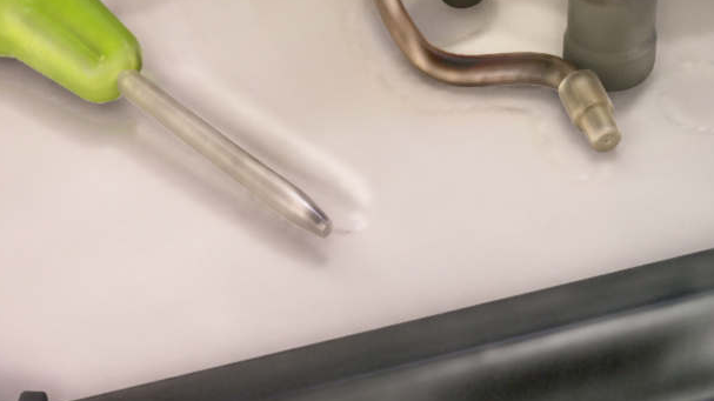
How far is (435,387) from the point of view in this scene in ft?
1.397

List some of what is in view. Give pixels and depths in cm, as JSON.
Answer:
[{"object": "green screwdriver", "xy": [78, 53], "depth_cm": 49.2}, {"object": "copper gas pipe", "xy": [559, 75], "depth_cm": 49.4}]

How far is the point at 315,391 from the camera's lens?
423 millimetres

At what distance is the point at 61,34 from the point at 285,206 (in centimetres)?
6.4

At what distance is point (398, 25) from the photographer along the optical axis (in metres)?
0.506

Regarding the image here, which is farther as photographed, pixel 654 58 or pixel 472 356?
pixel 654 58

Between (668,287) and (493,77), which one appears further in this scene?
(493,77)

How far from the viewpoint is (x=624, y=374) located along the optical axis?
43.2 centimetres

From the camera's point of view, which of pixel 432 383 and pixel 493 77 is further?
pixel 493 77

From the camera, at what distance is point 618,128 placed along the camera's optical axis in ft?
1.578

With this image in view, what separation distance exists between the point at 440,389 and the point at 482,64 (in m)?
0.094

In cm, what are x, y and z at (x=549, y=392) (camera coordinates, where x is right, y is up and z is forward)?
(3.3, -3.3, 43.0)

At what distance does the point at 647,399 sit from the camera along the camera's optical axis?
17.03 inches

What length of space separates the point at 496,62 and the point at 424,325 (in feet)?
0.271

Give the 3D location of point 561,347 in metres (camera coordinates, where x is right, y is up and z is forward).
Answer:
(0.035, -0.025, 0.430)

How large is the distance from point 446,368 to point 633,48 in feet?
0.314

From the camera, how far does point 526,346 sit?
16.89 inches

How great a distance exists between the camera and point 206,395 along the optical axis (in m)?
0.423
